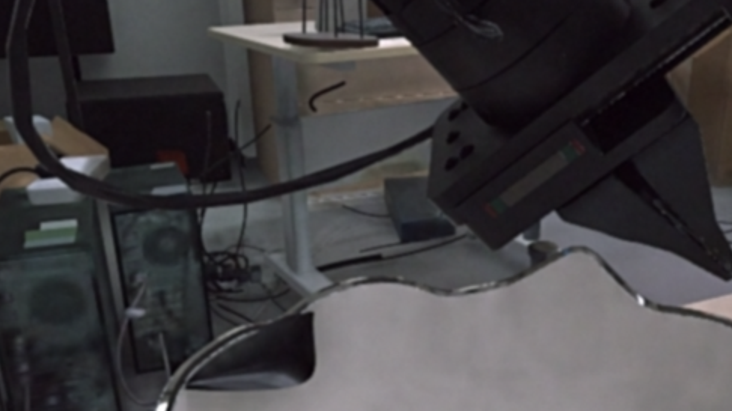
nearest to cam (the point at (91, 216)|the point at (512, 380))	point at (512, 380)
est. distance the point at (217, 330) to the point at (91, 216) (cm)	46
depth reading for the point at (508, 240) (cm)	22
